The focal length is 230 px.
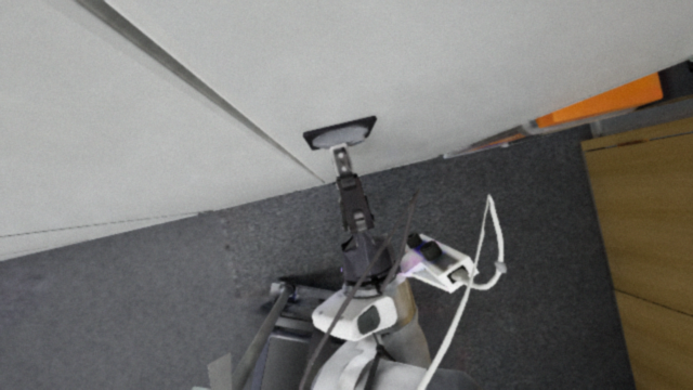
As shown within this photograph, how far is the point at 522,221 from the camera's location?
132.2 cm

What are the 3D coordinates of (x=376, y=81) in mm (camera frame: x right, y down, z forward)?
(23, -86, 171)

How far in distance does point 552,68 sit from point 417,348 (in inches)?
13.65

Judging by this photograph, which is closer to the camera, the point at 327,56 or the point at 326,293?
the point at 327,56

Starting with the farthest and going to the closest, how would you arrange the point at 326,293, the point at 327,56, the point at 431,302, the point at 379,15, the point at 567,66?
the point at 431,302, the point at 326,293, the point at 567,66, the point at 327,56, the point at 379,15

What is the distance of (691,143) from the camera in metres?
0.931

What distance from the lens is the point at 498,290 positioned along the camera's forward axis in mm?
1319

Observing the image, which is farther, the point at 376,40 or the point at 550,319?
the point at 550,319

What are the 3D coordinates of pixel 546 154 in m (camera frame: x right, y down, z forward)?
(1.173, -0.238, 1.325)

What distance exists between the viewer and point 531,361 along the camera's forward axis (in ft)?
4.347

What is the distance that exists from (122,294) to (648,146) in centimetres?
278.8

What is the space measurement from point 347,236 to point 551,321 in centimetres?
130.6

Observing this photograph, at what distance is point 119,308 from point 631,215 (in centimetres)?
281.2

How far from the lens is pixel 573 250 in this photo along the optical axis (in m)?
1.330

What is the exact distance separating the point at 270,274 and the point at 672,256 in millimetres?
1990

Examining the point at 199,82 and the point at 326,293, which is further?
the point at 326,293

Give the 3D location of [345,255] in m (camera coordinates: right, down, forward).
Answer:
(-0.001, 0.073, 0.273)

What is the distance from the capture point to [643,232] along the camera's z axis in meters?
1.147

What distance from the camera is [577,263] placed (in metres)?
1.331

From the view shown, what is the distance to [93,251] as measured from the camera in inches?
49.54

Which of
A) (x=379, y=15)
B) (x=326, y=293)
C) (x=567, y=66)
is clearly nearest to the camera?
(x=379, y=15)

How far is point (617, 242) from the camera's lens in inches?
49.92

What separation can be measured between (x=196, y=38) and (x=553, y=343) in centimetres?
201.4
